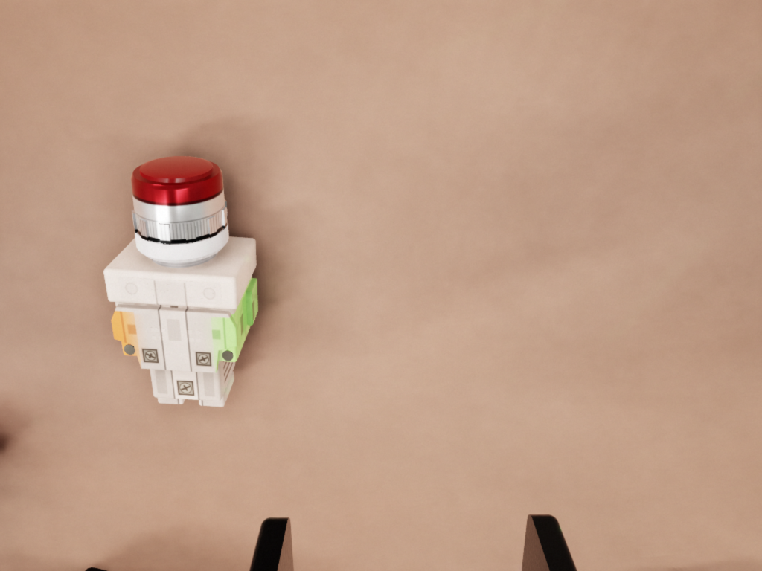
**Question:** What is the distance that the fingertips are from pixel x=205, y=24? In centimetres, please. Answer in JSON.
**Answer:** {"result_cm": 15}

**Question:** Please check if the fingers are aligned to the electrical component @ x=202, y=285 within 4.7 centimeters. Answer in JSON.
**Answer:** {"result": false}

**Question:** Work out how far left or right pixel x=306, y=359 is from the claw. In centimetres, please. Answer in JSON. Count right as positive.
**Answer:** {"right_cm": -3}

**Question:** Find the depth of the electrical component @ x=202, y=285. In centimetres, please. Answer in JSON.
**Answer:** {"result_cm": 17}

